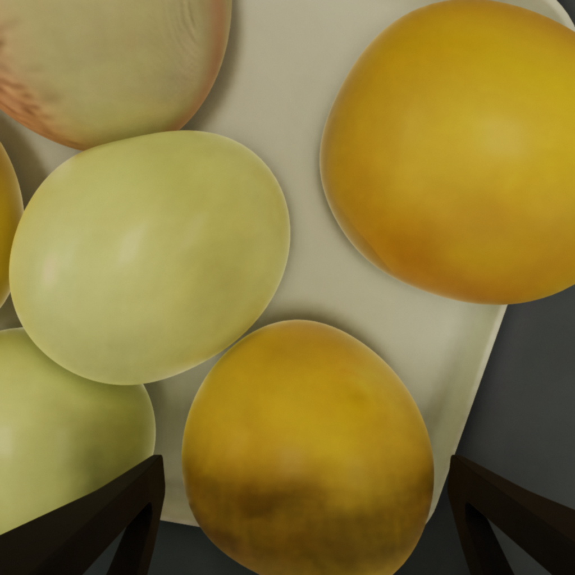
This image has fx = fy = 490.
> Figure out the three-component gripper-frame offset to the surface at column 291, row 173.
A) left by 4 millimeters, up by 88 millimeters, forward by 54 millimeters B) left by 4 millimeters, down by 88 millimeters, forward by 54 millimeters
A) left by 4 millimeters, up by 88 millimeters, forward by 54 millimeters
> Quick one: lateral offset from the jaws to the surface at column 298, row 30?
Left by 2 millimeters.
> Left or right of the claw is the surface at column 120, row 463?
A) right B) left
B) left
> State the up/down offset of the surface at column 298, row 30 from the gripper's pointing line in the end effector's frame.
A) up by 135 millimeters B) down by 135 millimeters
A) up by 135 millimeters
